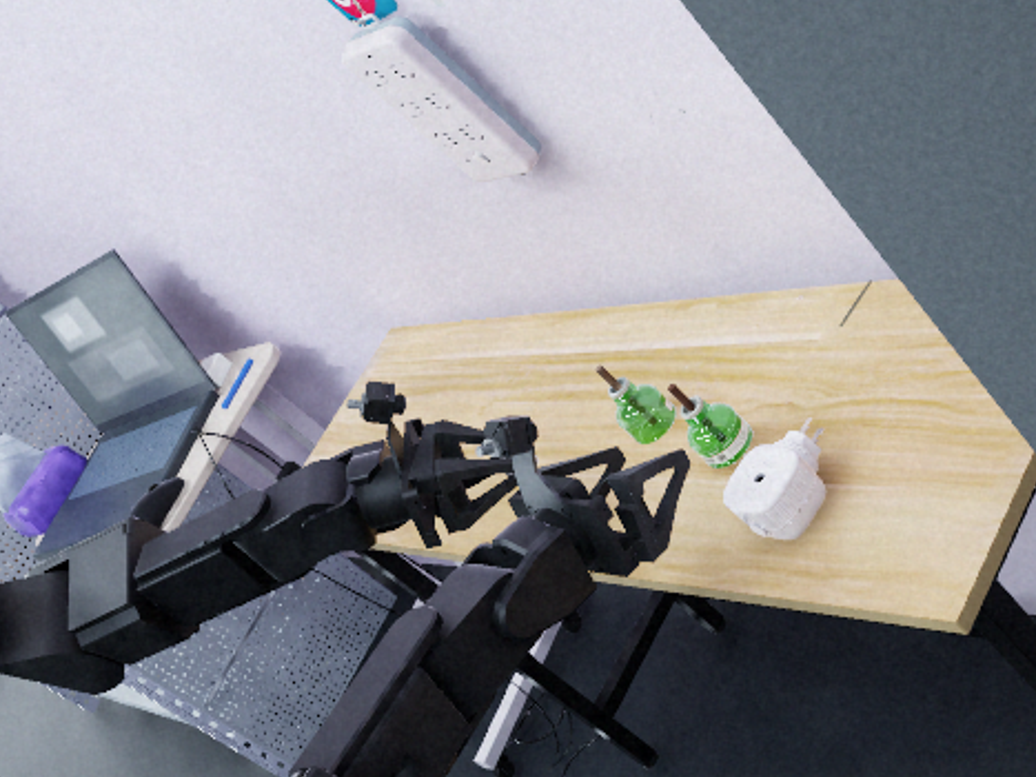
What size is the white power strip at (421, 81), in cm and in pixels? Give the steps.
Physical size ≈ 18.1 cm
Edge pixels: (364, 31), (525, 173)
Apparent size = √((525 - 364)² + (173 - 31)²) = 215 px
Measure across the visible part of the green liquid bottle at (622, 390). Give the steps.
Physical size ≈ 8.5 cm
Edge pixels: (598, 366), (665, 433)
Apparent size = √((665 - 598)² + (433 - 366)²) = 95 px
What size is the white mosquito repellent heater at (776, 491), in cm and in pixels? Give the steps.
Physical size ≈ 8.0 cm
Edge pixels: (747, 524), (818, 446)
Apparent size = √((818 - 747)² + (524 - 446)²) = 105 px
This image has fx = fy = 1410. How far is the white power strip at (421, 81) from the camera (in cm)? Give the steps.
Distance = focal length × physical size / apparent size = 1410 × 18.1 / 215 = 118.7 cm
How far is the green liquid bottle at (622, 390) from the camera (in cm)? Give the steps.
Distance = focal length × physical size / apparent size = 1410 × 8.5 / 95 = 126.2 cm
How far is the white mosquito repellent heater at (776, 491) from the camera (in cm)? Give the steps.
Distance = focal length × physical size / apparent size = 1410 × 8.0 / 105 = 107.4 cm
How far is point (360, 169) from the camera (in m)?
1.458
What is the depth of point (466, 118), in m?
1.217
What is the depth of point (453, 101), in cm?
119.9
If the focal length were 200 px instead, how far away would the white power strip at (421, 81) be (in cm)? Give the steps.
Distance = focal length × physical size / apparent size = 200 × 18.1 / 215 = 16.8 cm
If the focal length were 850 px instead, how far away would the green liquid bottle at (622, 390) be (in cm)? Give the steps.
Distance = focal length × physical size / apparent size = 850 × 8.5 / 95 = 76.1 cm
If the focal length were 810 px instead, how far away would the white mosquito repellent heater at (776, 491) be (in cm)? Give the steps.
Distance = focal length × physical size / apparent size = 810 × 8.0 / 105 = 61.7 cm
